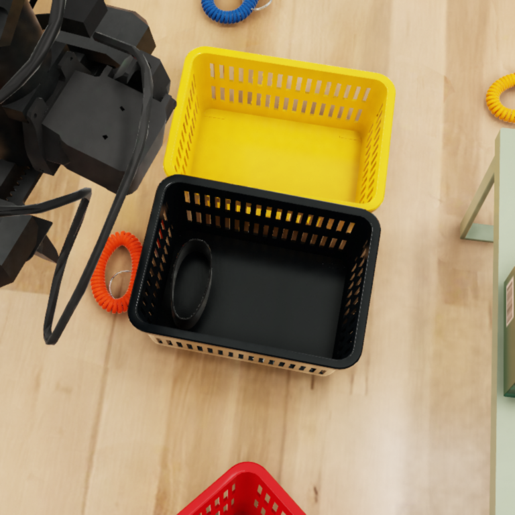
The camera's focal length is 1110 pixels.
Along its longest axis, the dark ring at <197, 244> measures 64 mm.
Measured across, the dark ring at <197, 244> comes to 28 mm.
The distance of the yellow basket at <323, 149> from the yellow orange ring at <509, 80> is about 160 mm.
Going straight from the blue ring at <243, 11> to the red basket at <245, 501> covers 388 mm.
